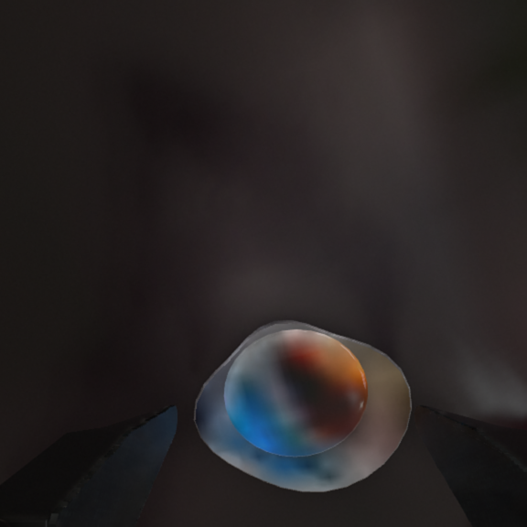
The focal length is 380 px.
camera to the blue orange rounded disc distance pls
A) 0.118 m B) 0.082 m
A
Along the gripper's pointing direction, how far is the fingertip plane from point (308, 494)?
0.020 m.
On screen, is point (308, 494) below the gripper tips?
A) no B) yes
B
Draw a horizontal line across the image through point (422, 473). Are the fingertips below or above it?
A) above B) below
A
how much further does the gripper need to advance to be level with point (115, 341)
0.006 m.
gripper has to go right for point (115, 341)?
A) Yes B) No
B
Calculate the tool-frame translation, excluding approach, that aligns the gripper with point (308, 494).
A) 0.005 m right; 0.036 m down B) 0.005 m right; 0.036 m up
A
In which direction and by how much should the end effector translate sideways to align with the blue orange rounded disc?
0.002 m right.
